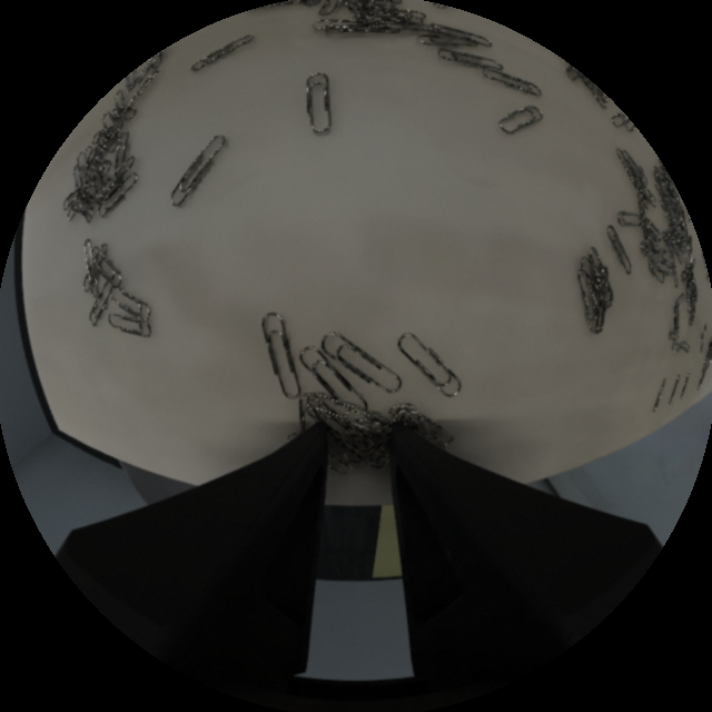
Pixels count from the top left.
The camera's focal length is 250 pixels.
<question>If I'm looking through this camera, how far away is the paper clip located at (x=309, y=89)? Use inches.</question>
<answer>It's roughly 1.8 inches from the lens.</answer>
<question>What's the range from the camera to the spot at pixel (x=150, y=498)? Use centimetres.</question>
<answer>Approximately 46.5 centimetres.</answer>
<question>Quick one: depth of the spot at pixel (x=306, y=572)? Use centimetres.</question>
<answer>It's about 4.6 centimetres away.</answer>
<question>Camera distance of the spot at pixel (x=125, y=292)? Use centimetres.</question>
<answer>The spot at pixel (x=125, y=292) sits about 6.5 centimetres away.</answer>
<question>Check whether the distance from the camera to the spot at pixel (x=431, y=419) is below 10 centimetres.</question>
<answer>yes</answer>
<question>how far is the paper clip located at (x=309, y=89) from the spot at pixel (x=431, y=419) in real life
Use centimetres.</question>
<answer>Estimated: 11.9 centimetres.</answer>
